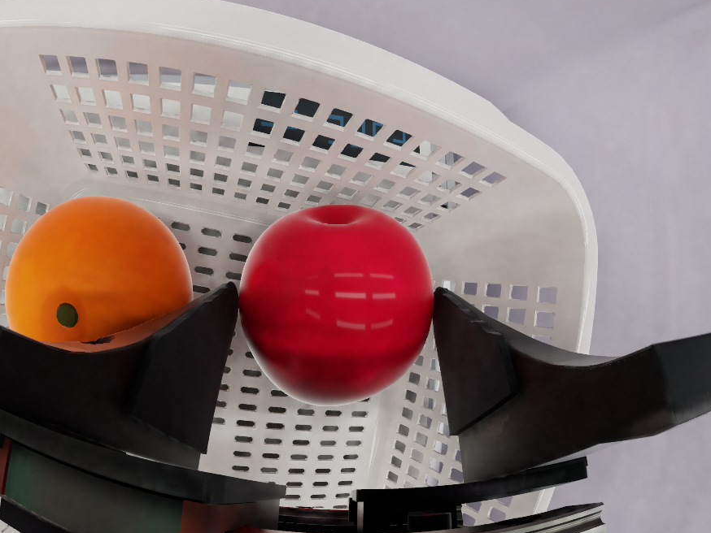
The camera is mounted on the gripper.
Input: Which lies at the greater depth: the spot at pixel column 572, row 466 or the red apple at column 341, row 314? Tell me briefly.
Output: I'd go with the red apple at column 341, row 314.
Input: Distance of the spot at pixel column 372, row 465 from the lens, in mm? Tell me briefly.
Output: It's roughly 197 mm from the lens.
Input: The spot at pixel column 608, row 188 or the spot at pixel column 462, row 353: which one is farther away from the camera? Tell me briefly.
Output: The spot at pixel column 608, row 188 is farther.
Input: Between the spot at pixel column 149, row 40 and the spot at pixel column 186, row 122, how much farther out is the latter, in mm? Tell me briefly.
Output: I'd say 35 mm.
